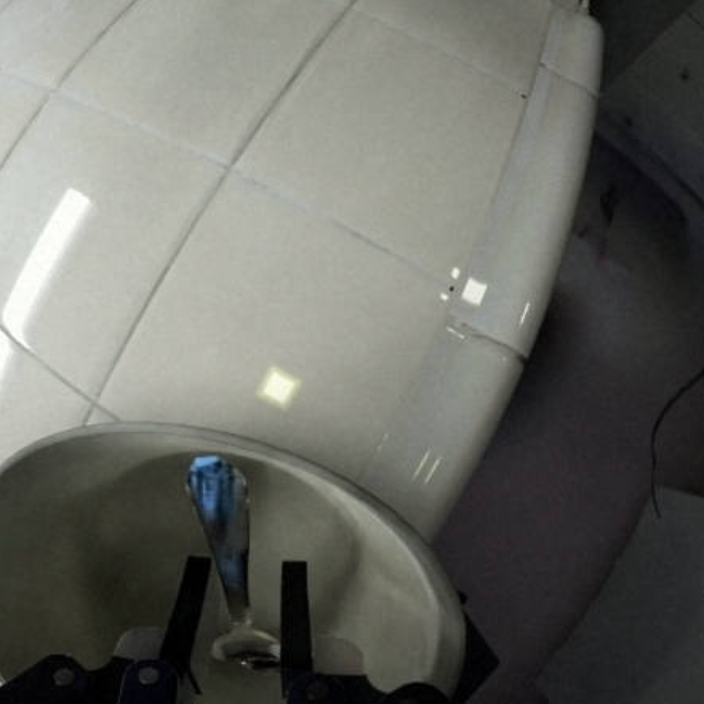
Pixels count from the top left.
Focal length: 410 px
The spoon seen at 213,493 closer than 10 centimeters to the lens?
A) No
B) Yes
B

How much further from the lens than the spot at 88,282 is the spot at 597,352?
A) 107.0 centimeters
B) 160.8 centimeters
A

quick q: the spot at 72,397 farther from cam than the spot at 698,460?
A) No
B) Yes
A

